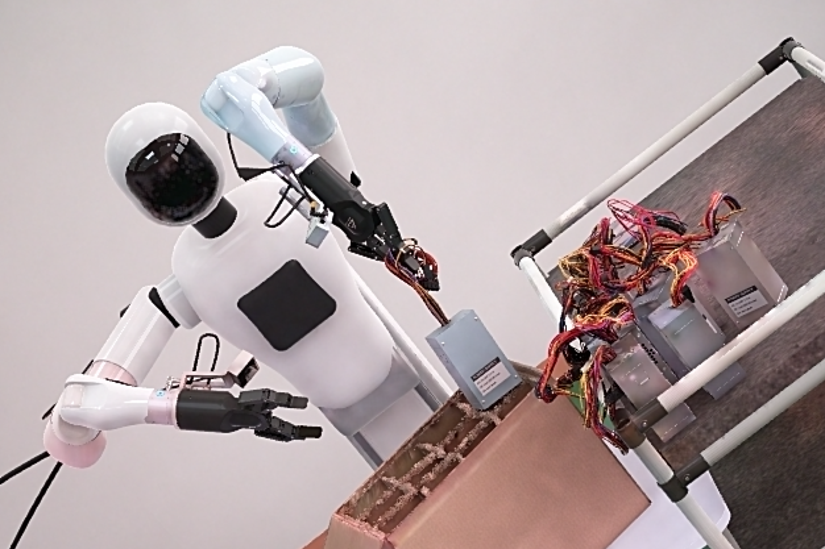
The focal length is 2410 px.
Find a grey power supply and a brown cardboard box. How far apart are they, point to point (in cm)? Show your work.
Grey power supply: pixel (639, 378), depth: about 372.4 cm
Brown cardboard box: pixel (525, 487), depth: about 401.2 cm
Gap across the image: about 25.3 cm
Depth gap = 401.2 - 372.4 = 28.8 cm
Total distance = sqrt(gap across the image^2 + depth gap^2) = sqrt(25.3^2 + 28.8^2) = 38.3 cm
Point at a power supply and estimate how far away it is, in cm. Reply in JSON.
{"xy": [467, 358], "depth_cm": 406.9}
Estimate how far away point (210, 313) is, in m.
4.45
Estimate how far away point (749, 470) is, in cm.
443.3
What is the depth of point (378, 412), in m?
4.75
